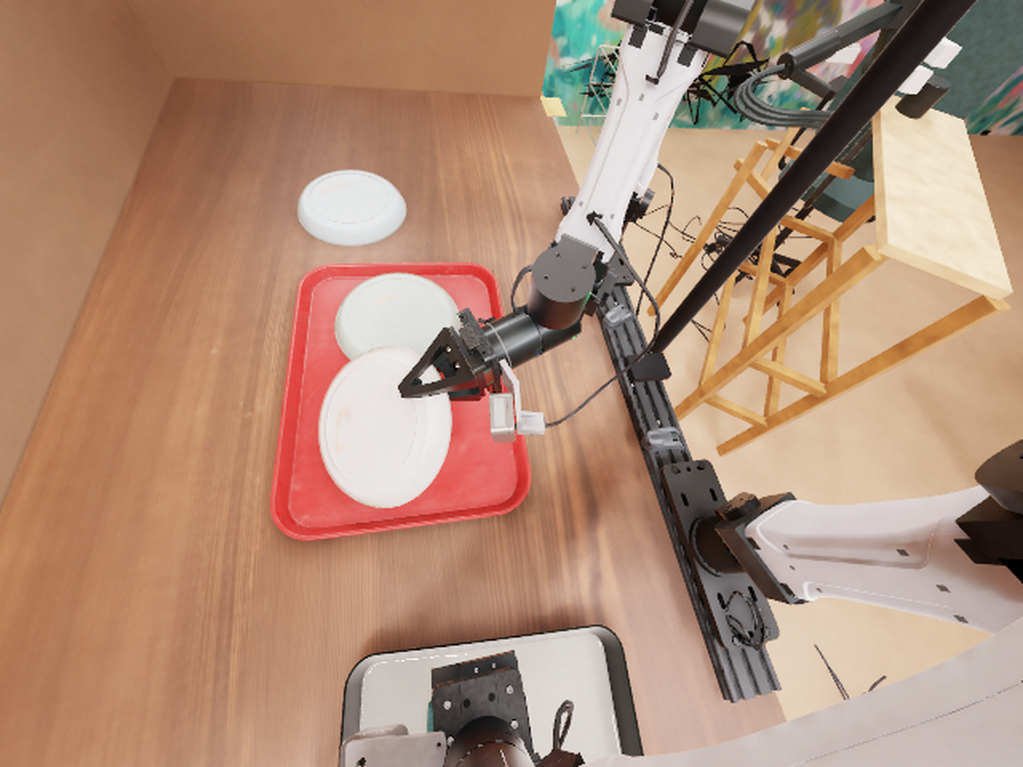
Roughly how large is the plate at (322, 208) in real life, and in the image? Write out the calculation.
Real span ~ 17.6 cm
Opposite edges: (297, 207), (405, 207)
Span in the image = 405 - 297 = 108 px
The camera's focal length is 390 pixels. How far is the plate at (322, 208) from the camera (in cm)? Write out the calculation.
Distance from the camera = focal length * real span / span in the image = 390 * 17.6 / 108 = 63.6 cm
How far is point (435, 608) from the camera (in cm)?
42.9
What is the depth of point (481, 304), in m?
0.634
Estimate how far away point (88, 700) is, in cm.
35.9
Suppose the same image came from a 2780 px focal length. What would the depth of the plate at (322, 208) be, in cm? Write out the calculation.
Distance from the camera = focal length * real span / span in the image = 2780 * 17.6 / 108 = 453.0 cm
